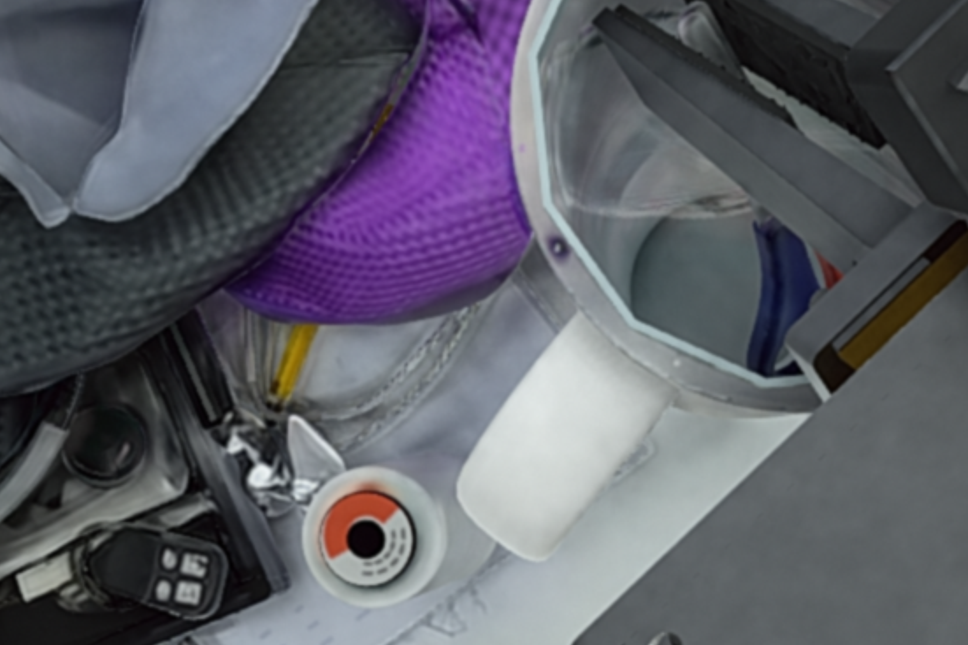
Does a 10 mm opening suffice to grasp the black key fob across its width? -> Nope.
Say the depth of the black key fob. Measure in millimetres. -> 410 mm.
The black key fob — real length in millimetres? -> 56 mm.
